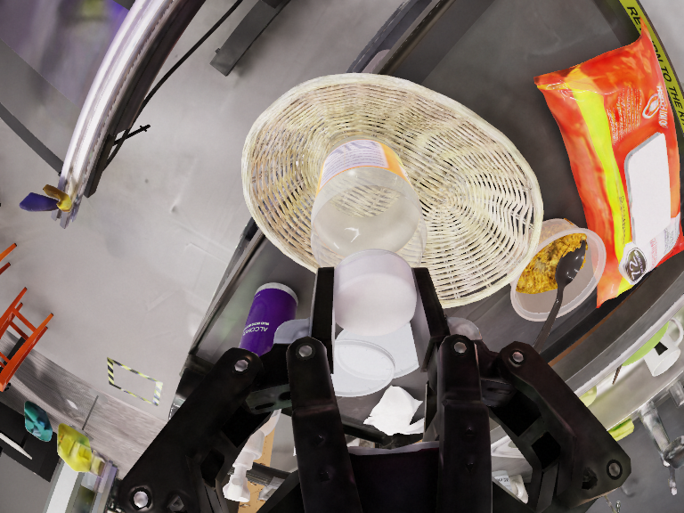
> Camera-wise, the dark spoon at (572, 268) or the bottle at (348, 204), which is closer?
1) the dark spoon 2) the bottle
2
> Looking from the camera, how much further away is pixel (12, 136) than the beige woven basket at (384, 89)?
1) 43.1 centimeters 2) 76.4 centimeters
2
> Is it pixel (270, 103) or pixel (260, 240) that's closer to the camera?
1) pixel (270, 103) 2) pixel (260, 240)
2
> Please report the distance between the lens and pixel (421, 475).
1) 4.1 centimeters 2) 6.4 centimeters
2
